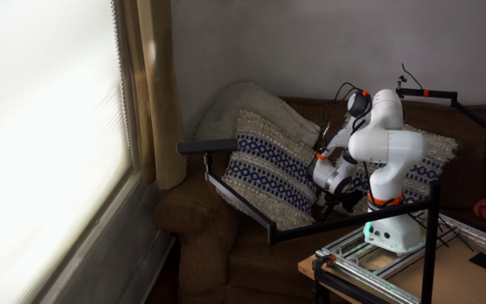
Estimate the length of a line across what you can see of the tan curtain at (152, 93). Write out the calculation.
Actual span ≈ 17.8 cm
Edges: (134, 95), (177, 91)
Span in the image = √((177 - 134)² + (95 - 91)²) = 43 px
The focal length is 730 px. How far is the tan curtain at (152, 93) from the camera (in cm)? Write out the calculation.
Depth = focal length · actual span / span in the image = 730 · 17.8 / 43 = 302.2 cm
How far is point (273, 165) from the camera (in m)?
3.16
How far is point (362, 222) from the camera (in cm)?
192.1
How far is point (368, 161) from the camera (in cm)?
243.8
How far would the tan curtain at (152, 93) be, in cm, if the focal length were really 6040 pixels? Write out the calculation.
Depth = focal length · actual span / span in the image = 6040 · 17.8 / 43 = 2500.3 cm
